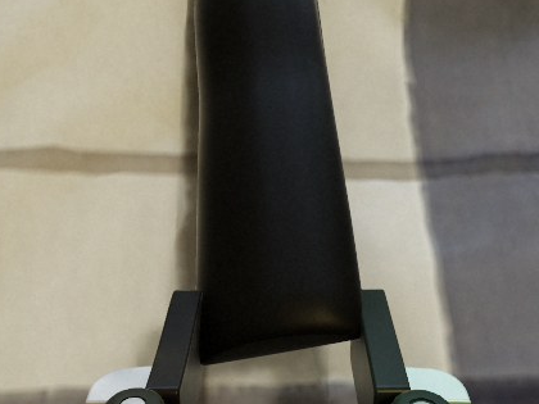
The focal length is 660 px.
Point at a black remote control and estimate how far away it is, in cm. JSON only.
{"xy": [290, 187], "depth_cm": 16.6}
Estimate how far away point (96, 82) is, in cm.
24.0
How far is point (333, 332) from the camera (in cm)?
14.7
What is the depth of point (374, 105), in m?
0.252
